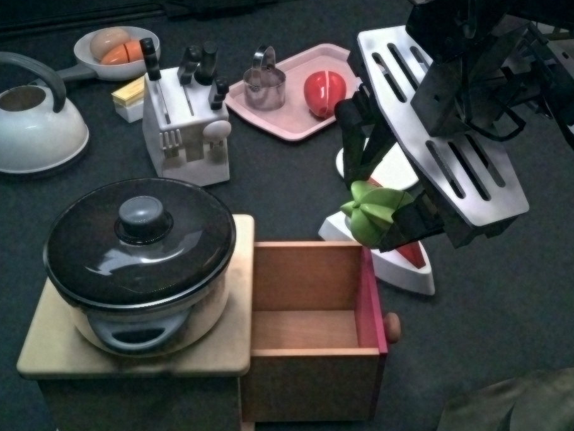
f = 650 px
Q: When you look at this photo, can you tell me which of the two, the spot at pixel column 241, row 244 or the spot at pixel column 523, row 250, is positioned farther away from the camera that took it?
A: the spot at pixel column 523, row 250
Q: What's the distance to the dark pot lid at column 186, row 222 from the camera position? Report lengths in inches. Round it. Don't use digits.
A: sixteen inches
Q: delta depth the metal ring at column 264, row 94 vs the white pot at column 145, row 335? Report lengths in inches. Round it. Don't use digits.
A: seventeen inches
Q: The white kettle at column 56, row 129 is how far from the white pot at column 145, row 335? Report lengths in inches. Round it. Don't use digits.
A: sixteen inches
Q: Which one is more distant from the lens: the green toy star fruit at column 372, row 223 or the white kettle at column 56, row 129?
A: the white kettle
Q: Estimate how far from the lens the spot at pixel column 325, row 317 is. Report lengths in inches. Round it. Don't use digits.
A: twenty-two inches
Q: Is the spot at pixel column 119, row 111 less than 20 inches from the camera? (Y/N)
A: N
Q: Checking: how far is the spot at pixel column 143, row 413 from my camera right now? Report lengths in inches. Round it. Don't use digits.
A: eighteen inches
